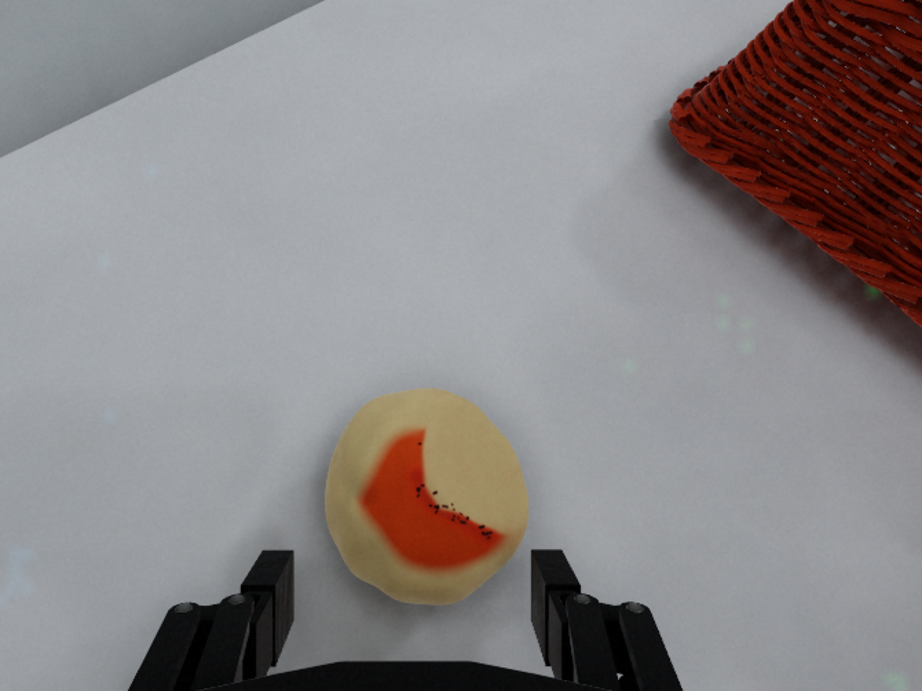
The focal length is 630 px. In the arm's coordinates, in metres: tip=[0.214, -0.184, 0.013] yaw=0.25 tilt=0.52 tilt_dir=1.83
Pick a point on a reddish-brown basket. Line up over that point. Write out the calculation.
Reddish-brown basket: pixel (911, 281)
Where the gripper would land: (412, 589)
Error right in the image ~ 0.171 m
Error up in the image ~ 0.099 m
Image right, in the arm's axes = (cos(yaw), sin(yaw)) = (cos(0.25), sin(0.25)) = (0.969, 0.247)
Image up, in the arm's axes = (-sin(yaw), cos(yaw)) = (-0.247, 0.969)
Move = error right * image right + error up * image up = 0.171 * (0.969, 0.247) + 0.099 * (-0.247, 0.969) = (0.141, 0.138) m
Target = tip + move = (0.214, -0.184) + (0.141, 0.138) = (0.355, -0.046) m
Distance to move = sqrt(0.141**2 + 0.138**2) = 0.197 m
Already lined up (within 0.02 m)? 0.197 >= 0.02, so no
